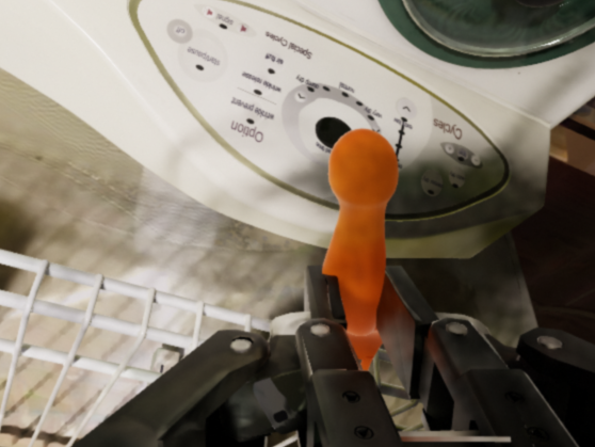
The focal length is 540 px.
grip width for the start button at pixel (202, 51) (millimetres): 29
